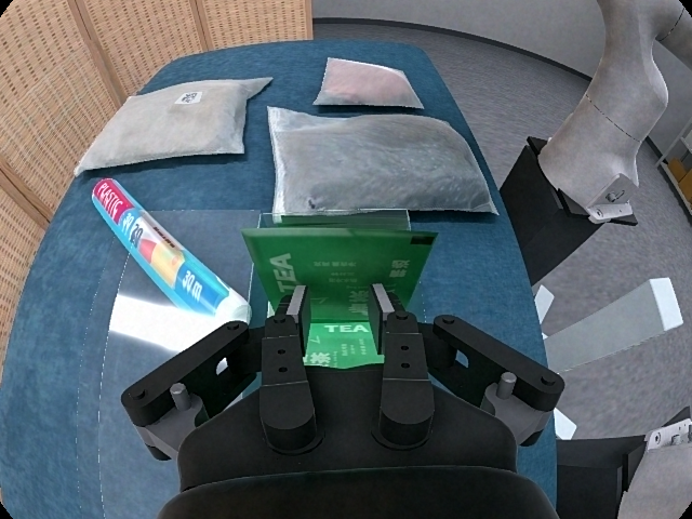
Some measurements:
- nearer to lens (point [406, 233] / point [273, 112]): point [406, 233]
- camera depth of the grey bag at [402, 157]: 11.2 in
- sensor-to-beige bag at [165, 133] distance: 12.9 in
- nearer of point [251, 40] and point [393, 112]: point [393, 112]
